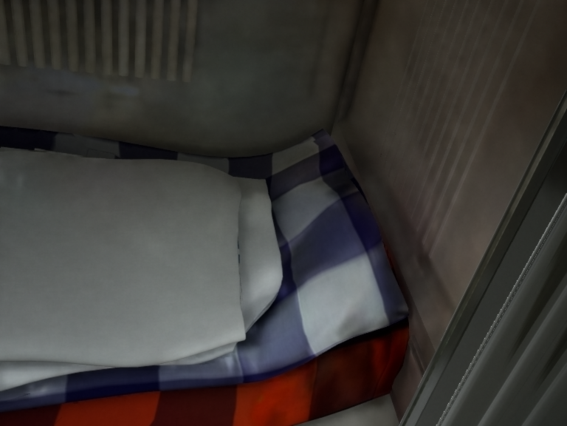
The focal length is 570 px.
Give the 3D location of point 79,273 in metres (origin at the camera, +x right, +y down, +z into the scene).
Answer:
(-0.100, 0.029, 0.277)

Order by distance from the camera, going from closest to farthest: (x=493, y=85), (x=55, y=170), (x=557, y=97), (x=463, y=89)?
(x=557, y=97), (x=493, y=85), (x=463, y=89), (x=55, y=170)

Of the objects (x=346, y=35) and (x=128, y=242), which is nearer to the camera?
(x=128, y=242)

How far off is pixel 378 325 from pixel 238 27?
233 millimetres

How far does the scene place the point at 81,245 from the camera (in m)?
0.294

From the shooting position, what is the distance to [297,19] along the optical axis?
0.405 m

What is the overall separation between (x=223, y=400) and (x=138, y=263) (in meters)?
0.082

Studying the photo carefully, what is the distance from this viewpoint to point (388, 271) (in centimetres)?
29.5

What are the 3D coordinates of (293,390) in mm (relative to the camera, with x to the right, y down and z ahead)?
(5, 91, 292)

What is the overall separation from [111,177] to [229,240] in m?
0.082

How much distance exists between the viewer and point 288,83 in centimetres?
43.4

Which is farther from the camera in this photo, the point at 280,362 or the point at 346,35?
the point at 346,35

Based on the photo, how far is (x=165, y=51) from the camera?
406mm

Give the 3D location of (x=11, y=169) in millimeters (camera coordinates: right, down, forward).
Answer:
(-149, -24, 312)

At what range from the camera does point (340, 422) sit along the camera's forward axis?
0.299m

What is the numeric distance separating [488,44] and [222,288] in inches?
6.81

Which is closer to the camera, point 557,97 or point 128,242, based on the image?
point 557,97

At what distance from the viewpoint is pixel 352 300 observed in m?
0.289

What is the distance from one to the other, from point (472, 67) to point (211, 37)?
203mm

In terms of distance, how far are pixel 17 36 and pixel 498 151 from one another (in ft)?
1.051

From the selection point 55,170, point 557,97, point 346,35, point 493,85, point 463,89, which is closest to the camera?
point 557,97

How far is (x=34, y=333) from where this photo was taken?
235 mm

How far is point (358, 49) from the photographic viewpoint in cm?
41.6
